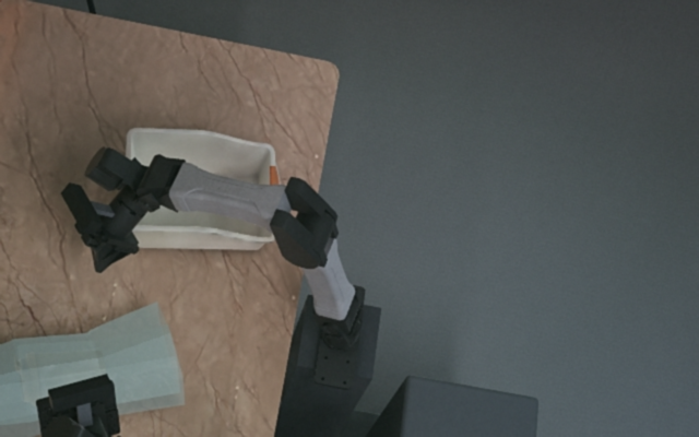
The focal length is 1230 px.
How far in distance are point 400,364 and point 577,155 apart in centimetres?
80.3

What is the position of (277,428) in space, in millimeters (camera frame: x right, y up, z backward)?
(-153, -449, -2625)

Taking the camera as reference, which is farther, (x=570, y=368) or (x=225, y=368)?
(x=570, y=368)

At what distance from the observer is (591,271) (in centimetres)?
323.8

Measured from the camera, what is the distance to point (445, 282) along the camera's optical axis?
3156mm

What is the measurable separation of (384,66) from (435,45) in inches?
6.54

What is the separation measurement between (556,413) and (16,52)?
156.4 centimetres

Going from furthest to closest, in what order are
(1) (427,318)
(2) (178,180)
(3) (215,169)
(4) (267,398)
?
(1) (427,318), (3) (215,169), (4) (267,398), (2) (178,180)

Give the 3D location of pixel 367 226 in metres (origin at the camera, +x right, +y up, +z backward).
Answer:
(0.047, -0.021, -3.185)

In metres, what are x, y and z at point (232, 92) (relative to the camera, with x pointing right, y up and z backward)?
(-0.233, 0.250, -2.435)

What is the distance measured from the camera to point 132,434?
2127mm

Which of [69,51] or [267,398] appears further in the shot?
[69,51]

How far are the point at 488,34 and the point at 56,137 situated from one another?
1.547 meters

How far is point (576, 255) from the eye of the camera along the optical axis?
127.96 inches

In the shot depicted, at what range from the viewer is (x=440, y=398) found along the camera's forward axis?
233.9 centimetres

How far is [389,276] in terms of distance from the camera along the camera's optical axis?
3137mm

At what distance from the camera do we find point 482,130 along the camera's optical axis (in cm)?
336.1

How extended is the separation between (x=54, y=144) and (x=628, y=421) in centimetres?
160.4

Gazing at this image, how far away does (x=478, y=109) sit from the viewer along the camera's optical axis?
3.387 m

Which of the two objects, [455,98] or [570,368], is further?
[455,98]

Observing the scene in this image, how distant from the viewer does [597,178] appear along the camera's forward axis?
3.358m

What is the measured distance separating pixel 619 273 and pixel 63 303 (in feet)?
5.287

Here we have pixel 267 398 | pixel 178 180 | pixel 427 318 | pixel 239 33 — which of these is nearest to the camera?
pixel 178 180
